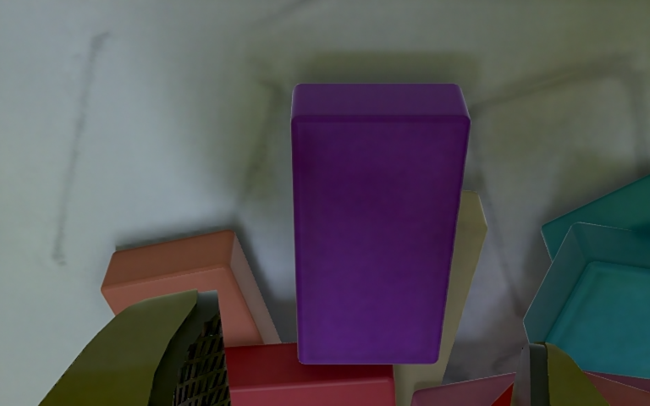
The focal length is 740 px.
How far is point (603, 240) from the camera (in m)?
0.144
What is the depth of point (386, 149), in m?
0.123
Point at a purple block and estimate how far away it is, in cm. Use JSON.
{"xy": [388, 233], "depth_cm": 13.4}
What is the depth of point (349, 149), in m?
0.123
